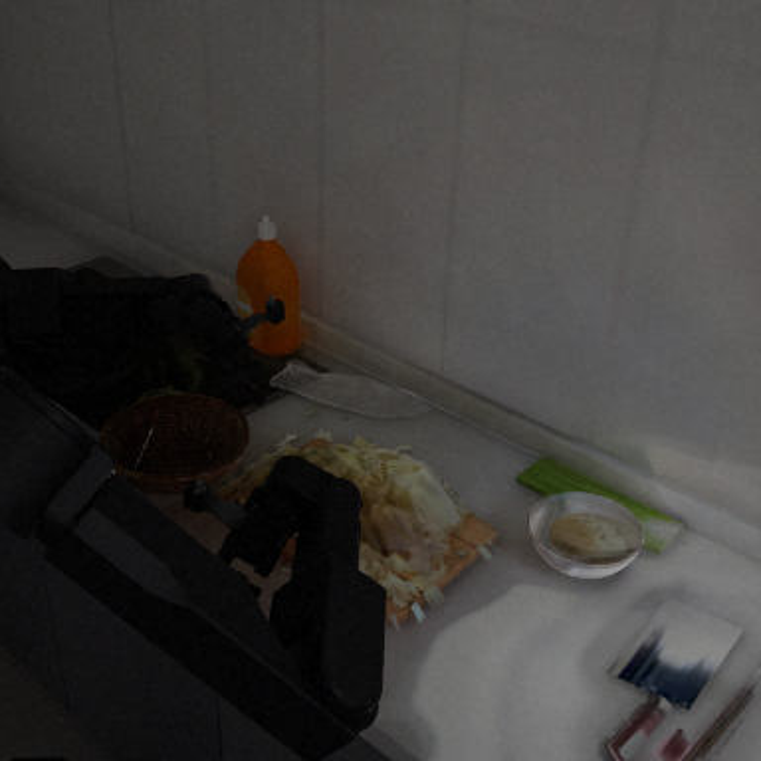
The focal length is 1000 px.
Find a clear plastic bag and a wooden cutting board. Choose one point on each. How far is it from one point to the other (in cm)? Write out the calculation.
Clear plastic bag: at (391, 399), depth ≈ 175.1 cm
Wooden cutting board: at (470, 540), depth ≈ 142.2 cm
Gap across the image ≈ 21.7 cm
Depth gap = 175.1 − 142.2 = 32.9 cm
Straight-line distance = √(gap across the image² + depth gap²) = √(21.7² + 32.9²) = 39.4 cm
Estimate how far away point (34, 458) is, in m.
0.84
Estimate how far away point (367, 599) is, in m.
1.02
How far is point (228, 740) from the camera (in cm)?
154.2
